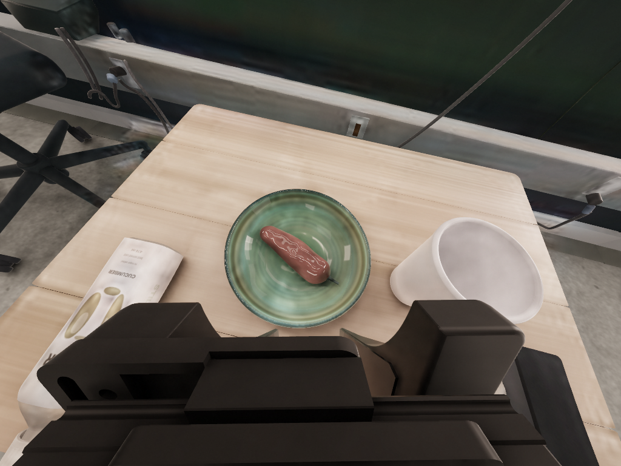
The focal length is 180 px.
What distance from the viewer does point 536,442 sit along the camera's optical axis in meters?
0.028

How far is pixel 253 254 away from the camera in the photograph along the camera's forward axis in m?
0.273

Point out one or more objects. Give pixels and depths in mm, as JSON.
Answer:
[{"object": "red pepper", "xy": [298, 261], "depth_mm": 251}, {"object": "chair", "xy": [39, 162], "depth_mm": 660}]

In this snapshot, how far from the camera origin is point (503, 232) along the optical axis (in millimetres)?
189

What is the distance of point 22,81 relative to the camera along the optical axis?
0.432 meters

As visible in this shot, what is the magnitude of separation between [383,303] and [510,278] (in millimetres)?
145

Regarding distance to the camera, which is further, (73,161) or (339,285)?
(73,161)

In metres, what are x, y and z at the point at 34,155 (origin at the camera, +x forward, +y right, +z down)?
(0.658, -1.012, -0.283)

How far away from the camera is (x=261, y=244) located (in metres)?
0.284

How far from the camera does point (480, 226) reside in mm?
195

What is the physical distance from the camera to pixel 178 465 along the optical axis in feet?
0.071

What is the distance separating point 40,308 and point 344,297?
40.5 cm

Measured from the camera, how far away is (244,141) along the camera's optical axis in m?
0.401

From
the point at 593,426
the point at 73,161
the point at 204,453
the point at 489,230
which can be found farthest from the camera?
the point at 73,161

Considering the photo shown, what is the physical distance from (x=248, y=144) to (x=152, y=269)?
0.305 metres

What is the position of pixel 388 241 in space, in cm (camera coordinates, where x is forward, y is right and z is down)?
(32.3, 14.0, 1.5)

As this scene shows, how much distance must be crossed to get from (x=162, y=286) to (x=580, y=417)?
1.685 ft

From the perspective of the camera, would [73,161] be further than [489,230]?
Yes
